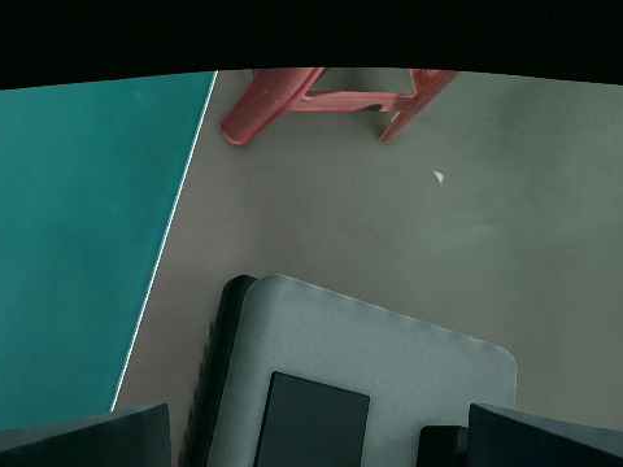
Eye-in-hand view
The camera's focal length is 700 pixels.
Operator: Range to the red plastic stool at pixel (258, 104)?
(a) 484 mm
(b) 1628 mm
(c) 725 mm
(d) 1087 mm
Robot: (d) 1087 mm
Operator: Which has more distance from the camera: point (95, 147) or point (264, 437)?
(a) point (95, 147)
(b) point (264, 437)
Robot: (b) point (264, 437)
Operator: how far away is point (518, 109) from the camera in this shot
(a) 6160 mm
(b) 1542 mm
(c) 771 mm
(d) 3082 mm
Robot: (b) 1542 mm
